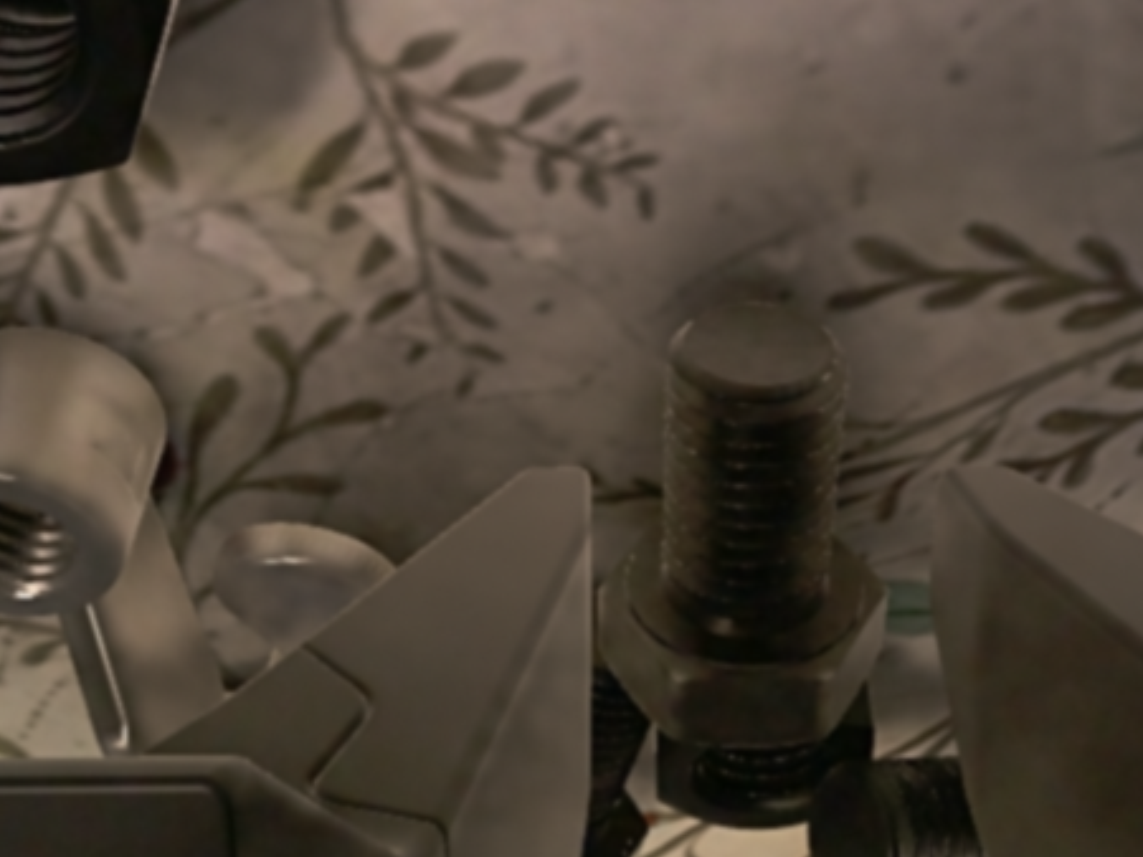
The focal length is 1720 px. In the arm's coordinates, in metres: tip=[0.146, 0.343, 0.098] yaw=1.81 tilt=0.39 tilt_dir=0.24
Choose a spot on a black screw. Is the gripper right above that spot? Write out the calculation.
Black screw: at (789, 627)
Going straight down, the gripper lands at: (733, 241)
Error right in the picture: about 0.005 m
Error up in the picture: about -0.026 m
Picture right, in the arm's axes = (cos(yaw), sin(yaw)) = (cos(1.81), sin(1.81)) = (-0.237, 0.972)
Picture up, in the arm's axes = (-sin(yaw), cos(yaw)) = (-0.972, -0.237)
Move = error right * picture right + error up * picture up = 0.005 * (-0.237, 0.972) + (-0.026) * (-0.972, -0.237) = (0.024, 0.011) m
New position = tip + move = (0.146, 0.343) + (0.024, 0.011) = (0.170, 0.354) m
Distance to move = sqrt(0.024^2 + 0.011^2) = 0.026 m
Lined up (within 0.02 m)? 0.026 >= 0.02, so no
